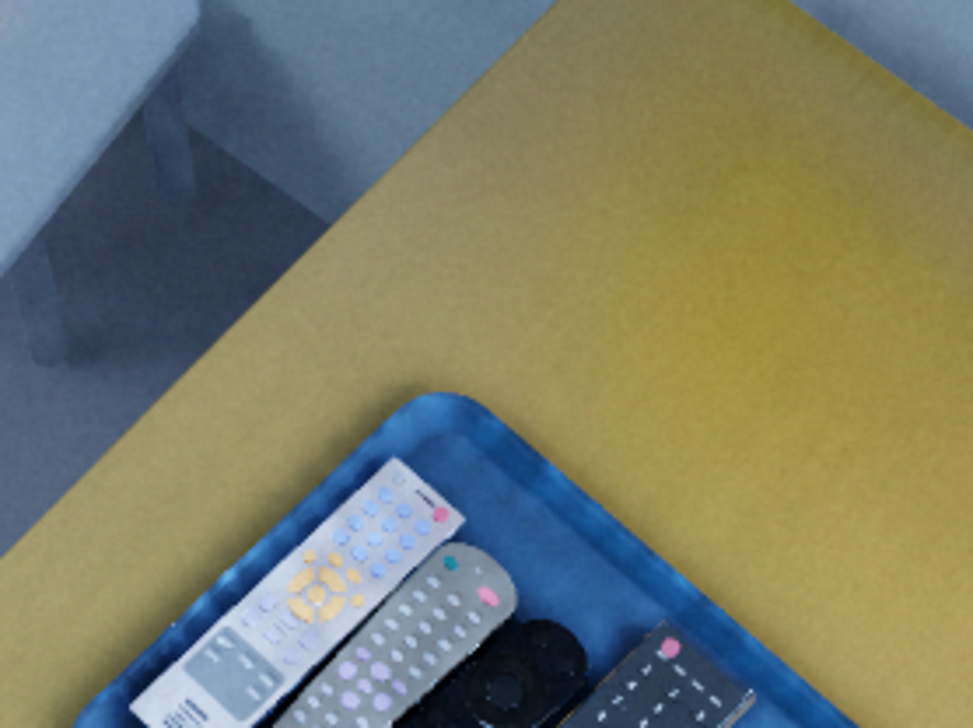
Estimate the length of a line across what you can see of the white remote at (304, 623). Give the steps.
Real size ≈ 4.7 cm
Opposite edges: (262, 579), (332, 652)
Size in the image = √((332 − 262)² + (652 − 579)²) = 101 px
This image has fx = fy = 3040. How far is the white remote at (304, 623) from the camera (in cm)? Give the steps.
Depth = focal length × real size / size in the image = 3040 × 4.7 / 101 = 141.5 cm
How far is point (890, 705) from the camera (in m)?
1.391
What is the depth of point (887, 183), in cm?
151.0
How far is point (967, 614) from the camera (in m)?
1.412
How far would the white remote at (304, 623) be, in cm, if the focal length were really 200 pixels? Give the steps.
Depth = focal length × real size / size in the image = 200 × 4.7 / 101 = 9.3 cm
